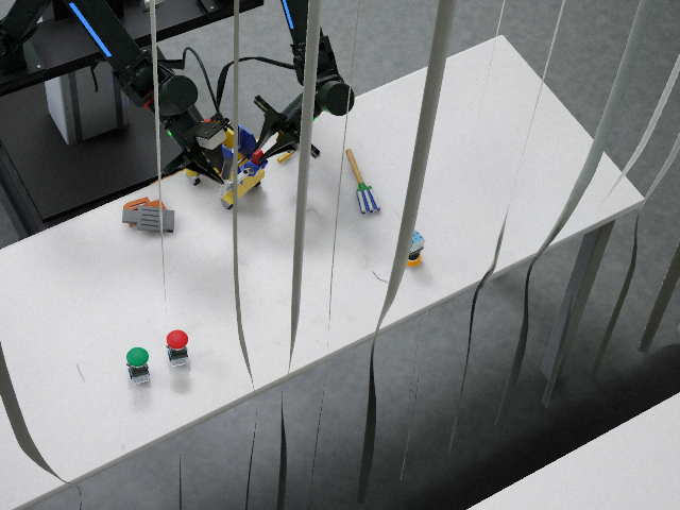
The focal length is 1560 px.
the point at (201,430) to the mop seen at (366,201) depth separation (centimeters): 54
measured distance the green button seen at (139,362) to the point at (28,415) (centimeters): 23
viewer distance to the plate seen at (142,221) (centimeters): 312
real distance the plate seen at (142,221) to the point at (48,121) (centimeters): 90
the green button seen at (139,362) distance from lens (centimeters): 288
